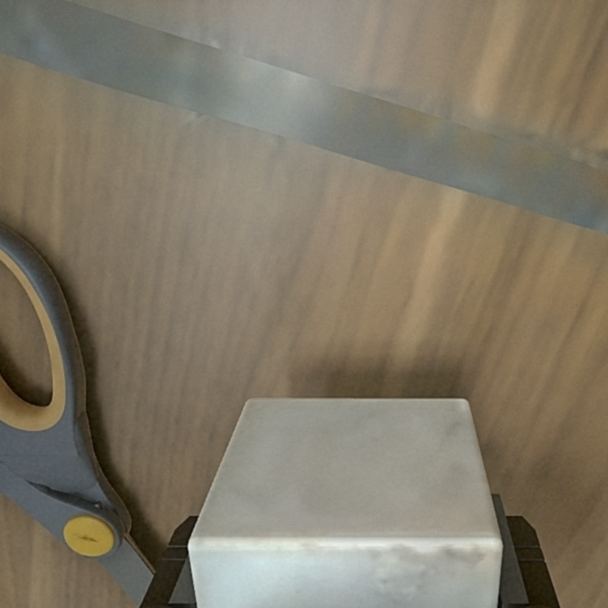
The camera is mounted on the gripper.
> lateral delta fingertips to the scissors at (93, 524)
Measure in inches.
3.5 left
> Measured only along the gripper's pointing direction, how far away from the fingertips is the scissors at (93, 524), in inches?
1.8
